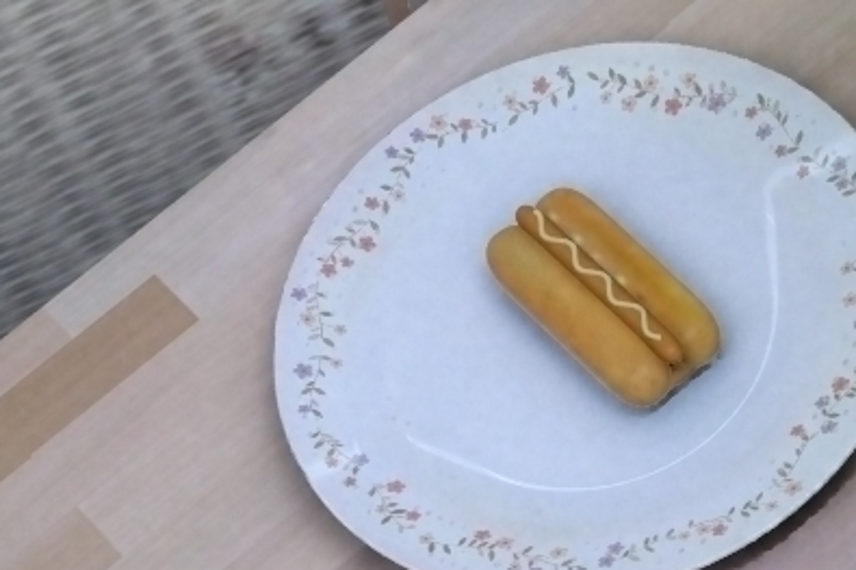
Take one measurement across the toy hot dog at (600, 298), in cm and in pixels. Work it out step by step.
Actual span ≈ 5.0 cm
Edge pixels: (559, 343), (647, 249)
Span in the image = sqrt((647 - 559)^2 + (343 - 249)^2) = 129 px
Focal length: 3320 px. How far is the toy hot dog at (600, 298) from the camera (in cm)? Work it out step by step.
Depth = focal length * actual span / span in the image = 3320 * 5.0 / 129 = 128.7 cm
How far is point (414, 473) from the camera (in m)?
1.278
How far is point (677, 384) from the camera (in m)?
1.268
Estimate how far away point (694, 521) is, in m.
1.227
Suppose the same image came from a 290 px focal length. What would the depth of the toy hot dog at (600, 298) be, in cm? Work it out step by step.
Depth = focal length * actual span / span in the image = 290 * 5.0 / 129 = 11.2 cm
